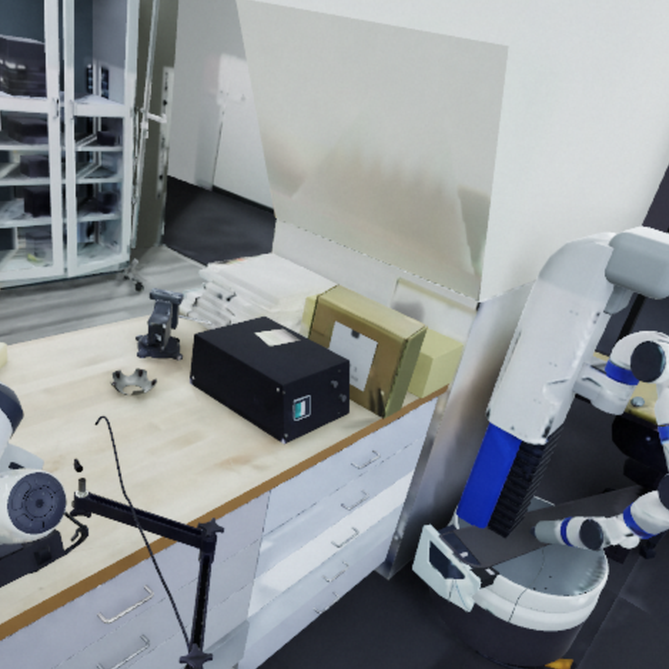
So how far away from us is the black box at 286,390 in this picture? About 5 ft
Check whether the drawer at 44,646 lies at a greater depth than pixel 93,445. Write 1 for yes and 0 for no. 0
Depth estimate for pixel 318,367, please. About 5 ft
